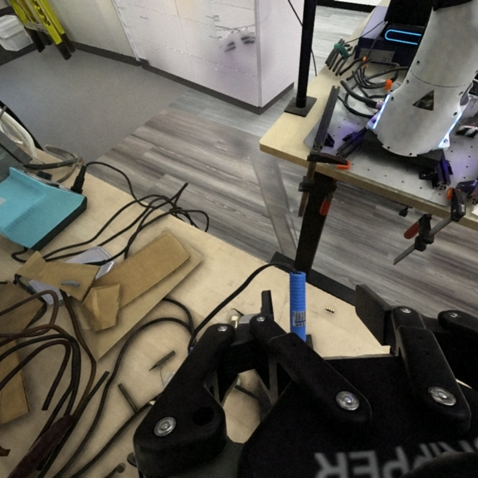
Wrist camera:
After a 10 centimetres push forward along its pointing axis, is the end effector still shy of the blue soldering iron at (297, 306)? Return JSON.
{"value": false}

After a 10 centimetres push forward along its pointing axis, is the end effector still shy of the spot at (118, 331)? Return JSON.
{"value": true}

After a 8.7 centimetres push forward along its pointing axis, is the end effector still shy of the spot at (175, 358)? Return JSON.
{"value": true}

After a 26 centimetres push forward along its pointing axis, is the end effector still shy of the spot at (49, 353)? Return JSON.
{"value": false}

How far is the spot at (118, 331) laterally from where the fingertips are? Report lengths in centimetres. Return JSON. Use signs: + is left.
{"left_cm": 25.6}

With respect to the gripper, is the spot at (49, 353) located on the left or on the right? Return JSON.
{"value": "left"}

